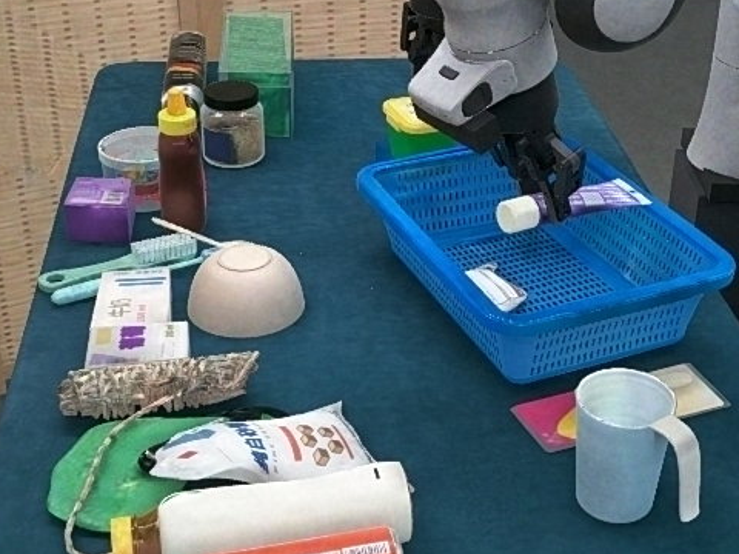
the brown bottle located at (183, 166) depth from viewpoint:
1.3 meters
